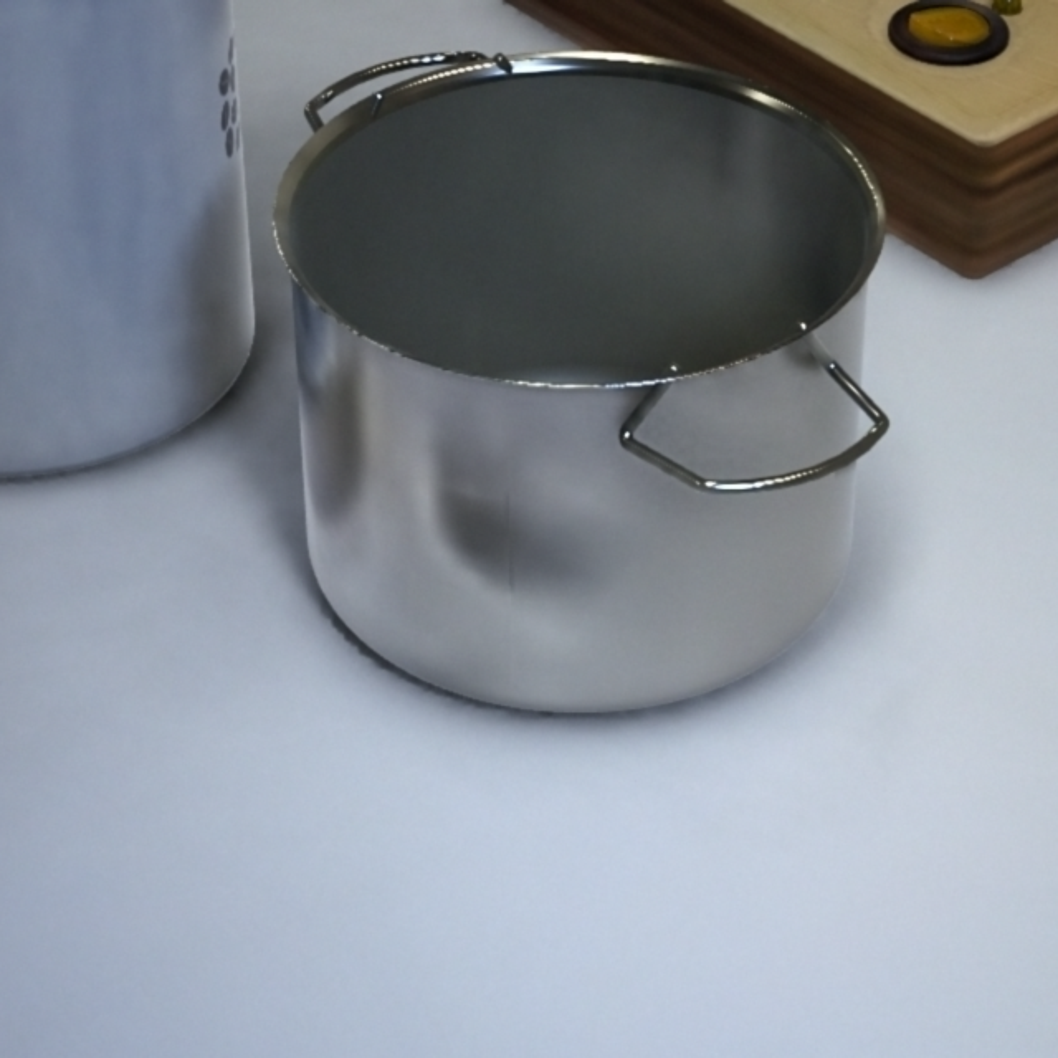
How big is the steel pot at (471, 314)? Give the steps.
Real size ≈ 8.7 cm
Edge pixels: (297, 385), (861, 376)
Size in the image = sqrt((861 - 297)^2 + (385 - 376)^2) = 564 px
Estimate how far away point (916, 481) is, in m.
0.59
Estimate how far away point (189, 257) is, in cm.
57.6
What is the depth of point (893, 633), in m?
0.56
